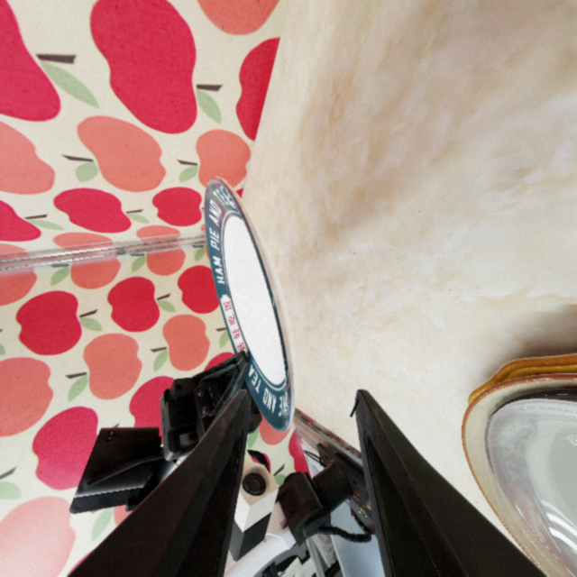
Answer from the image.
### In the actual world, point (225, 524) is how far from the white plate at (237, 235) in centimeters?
14.8 cm

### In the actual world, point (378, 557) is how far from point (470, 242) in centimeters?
64.9 cm

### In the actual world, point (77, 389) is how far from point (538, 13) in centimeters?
95.6 cm

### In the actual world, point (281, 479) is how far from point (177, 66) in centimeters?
106.6 cm

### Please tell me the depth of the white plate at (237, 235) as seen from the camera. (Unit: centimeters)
15.6 cm

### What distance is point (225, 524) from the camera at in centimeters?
6.8 cm

